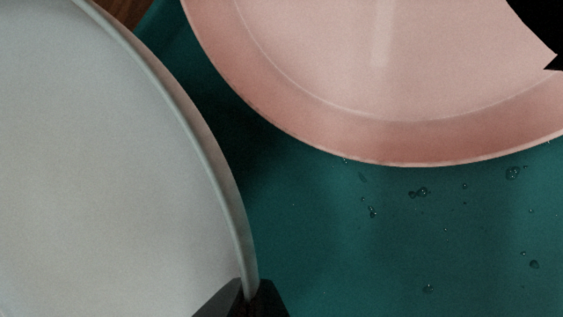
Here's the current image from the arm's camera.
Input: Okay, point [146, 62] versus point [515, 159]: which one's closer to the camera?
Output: I'd say point [146, 62].
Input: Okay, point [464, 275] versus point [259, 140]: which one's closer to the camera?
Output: I'd say point [464, 275].
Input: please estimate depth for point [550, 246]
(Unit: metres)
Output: That's 0.137 metres.
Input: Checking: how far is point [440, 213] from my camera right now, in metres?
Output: Point [440, 213] sits about 0.152 metres away.
